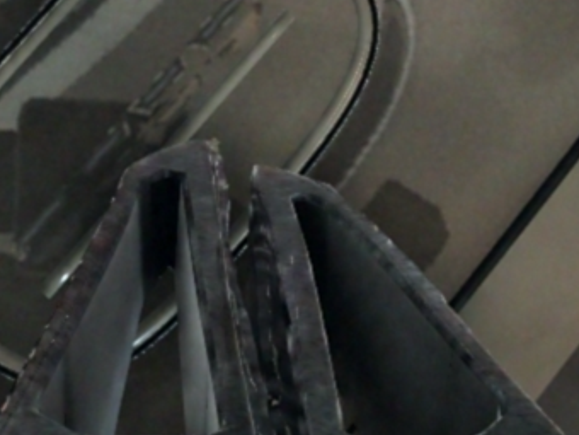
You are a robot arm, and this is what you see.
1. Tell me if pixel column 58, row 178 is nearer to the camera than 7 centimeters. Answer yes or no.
no
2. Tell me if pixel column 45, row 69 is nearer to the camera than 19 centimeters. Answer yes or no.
yes
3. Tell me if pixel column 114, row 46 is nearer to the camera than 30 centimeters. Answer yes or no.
yes
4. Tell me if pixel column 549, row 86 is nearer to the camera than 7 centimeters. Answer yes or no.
no
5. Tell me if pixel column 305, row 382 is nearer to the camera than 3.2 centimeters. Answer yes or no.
no
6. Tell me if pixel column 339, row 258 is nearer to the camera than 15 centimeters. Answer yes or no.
yes
